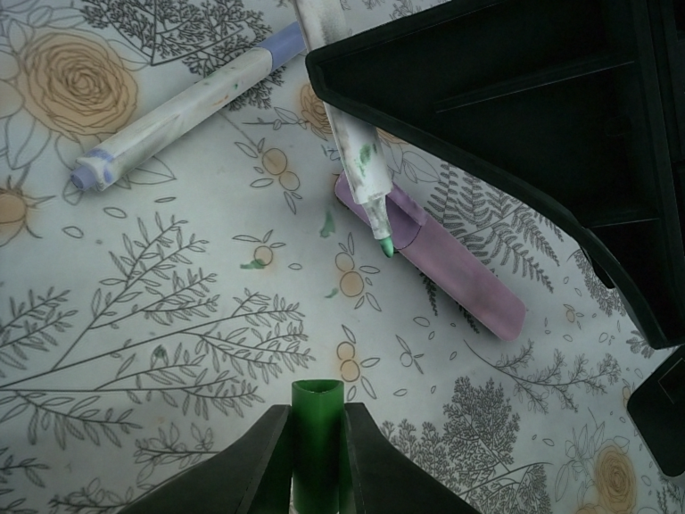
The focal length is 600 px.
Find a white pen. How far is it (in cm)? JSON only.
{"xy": [353, 151], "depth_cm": 17.0}
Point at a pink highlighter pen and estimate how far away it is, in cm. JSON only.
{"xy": [466, 270], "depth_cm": 27.7}
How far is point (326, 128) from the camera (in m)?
0.269
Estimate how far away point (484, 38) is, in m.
0.150
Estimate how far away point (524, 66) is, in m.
0.151
